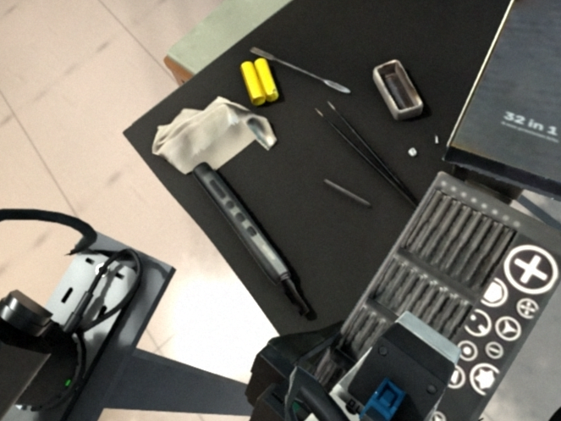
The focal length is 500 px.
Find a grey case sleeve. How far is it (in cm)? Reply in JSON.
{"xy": [551, 107], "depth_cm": 33.9}
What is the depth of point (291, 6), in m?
0.59
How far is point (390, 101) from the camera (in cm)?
48.2
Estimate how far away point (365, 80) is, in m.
0.52
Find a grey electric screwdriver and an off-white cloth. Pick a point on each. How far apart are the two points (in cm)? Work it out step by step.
Grey electric screwdriver: at (239, 217), depth ≈ 45.3 cm
Off-white cloth: at (195, 137), depth ≈ 50.8 cm
Gap across the image ≈ 8.7 cm
Depth gap = 50.8 − 45.3 = 5.5 cm
Total distance = √(gap across the image² + depth gap²) = √(8.7² + 5.5²) = 10.3 cm
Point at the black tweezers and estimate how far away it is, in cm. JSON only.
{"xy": [402, 191], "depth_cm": 44.2}
